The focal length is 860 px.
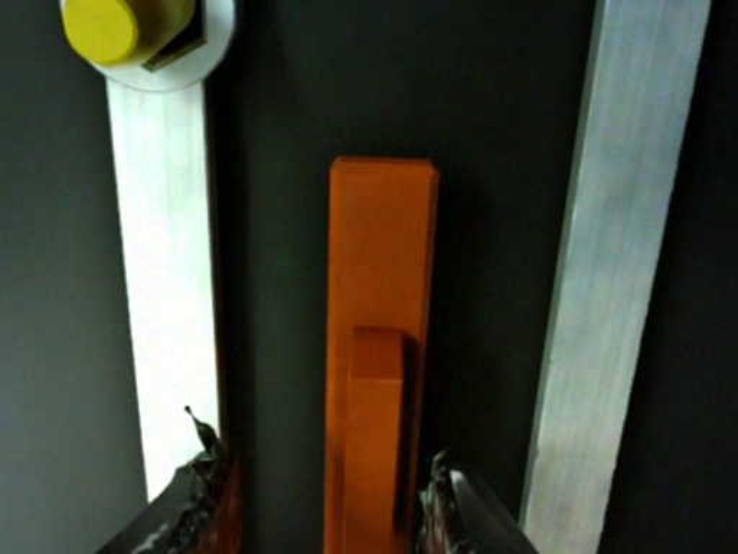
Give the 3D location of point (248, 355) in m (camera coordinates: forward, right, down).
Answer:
(0.118, -0.017, 0.011)

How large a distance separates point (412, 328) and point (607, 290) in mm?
25

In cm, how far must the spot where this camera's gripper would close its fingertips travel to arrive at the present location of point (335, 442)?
1.3

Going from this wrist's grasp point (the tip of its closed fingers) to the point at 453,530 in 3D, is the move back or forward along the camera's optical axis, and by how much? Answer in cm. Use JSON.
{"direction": "back", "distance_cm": 2.0}

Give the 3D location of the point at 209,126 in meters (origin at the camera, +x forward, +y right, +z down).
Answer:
(0.100, -0.019, -0.018)

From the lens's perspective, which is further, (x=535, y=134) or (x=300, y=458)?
(x=300, y=458)

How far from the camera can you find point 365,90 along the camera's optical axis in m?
0.10

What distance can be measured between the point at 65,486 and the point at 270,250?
0.05m

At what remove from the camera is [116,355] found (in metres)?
0.12

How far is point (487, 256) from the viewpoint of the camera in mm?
110

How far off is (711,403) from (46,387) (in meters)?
0.09

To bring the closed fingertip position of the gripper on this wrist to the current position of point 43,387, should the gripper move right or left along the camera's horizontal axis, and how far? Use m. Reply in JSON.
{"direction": "left", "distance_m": 0.043}

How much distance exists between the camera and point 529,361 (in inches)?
4.61

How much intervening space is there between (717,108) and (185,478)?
0.07m

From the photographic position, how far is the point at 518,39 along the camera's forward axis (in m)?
0.10

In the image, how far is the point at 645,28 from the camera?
9.1cm

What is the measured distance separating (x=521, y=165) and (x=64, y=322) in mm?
64

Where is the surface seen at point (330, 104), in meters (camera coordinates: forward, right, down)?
(0.102, -0.005, -0.020)

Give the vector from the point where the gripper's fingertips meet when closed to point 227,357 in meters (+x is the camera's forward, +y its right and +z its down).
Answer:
(0.020, -0.016, -0.014)

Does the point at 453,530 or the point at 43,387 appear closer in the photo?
the point at 453,530

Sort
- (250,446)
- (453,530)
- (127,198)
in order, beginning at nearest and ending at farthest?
1. (453,530)
2. (127,198)
3. (250,446)

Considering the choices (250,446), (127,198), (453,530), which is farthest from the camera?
(250,446)

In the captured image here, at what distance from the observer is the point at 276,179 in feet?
0.35

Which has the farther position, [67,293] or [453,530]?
[67,293]

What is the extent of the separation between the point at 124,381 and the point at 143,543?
50mm

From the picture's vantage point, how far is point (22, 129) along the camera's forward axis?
0.342 ft

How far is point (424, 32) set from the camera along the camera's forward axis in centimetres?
9.8
